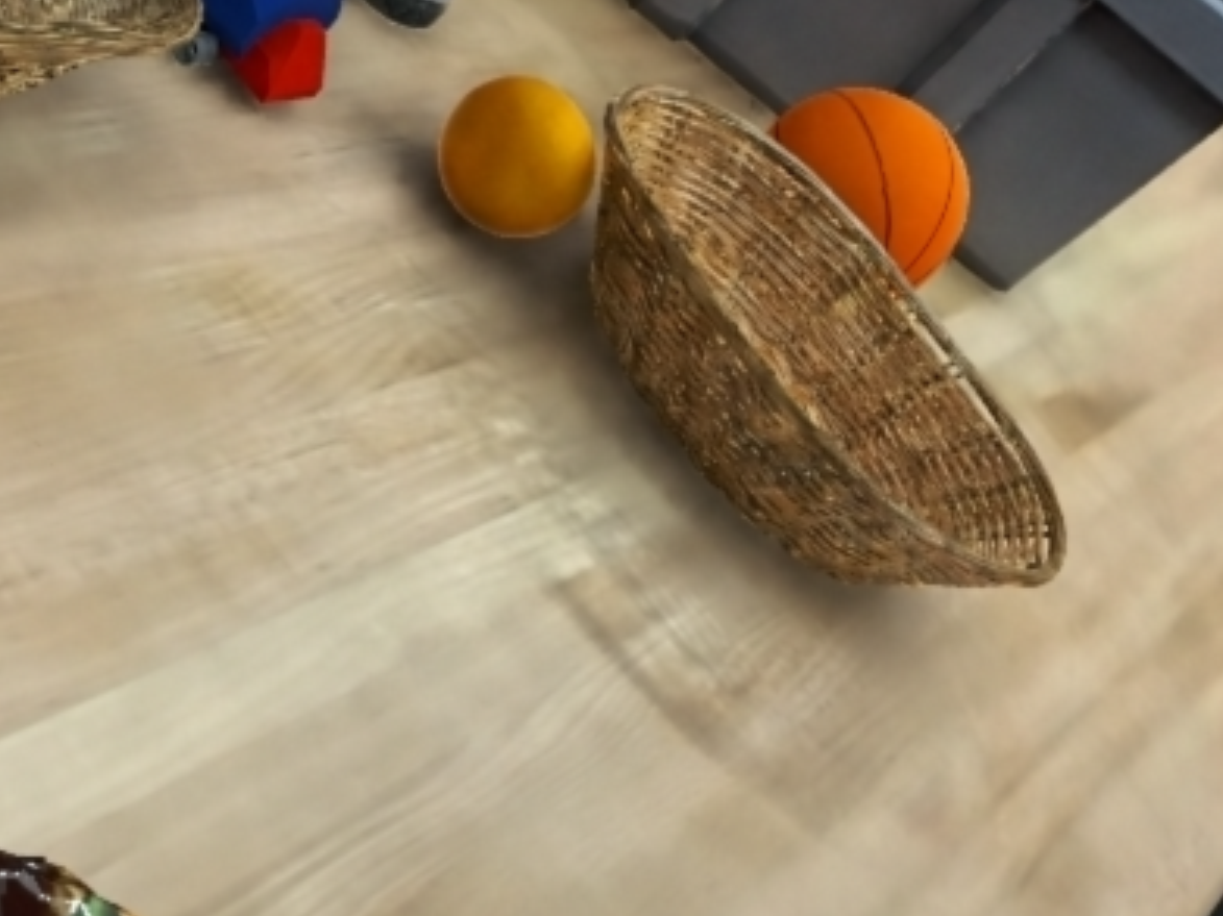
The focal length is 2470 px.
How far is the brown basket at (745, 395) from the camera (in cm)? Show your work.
Real size ≈ 19.8 cm
Edges: (604, 123), (968, 587)
Size in pixels = √((968 - 604)² + (587 - 123)²) = 590 px
Distance from the camera = focal length × real size / size in pixels = 2470 × 19.8 / 590 = 82.9 cm
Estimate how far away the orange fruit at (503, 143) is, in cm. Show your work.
Real size ≈ 5.6 cm
Edges: (460, 100), (575, 215)
Size in pixels = √((575 - 460)² + (215 - 100)²) = 163 px
Distance from the camera = focal length × real size / size in pixels = 2470 × 5.6 / 163 = 84.9 cm
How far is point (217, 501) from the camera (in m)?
0.67
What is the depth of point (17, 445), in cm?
63.2
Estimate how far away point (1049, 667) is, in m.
0.91
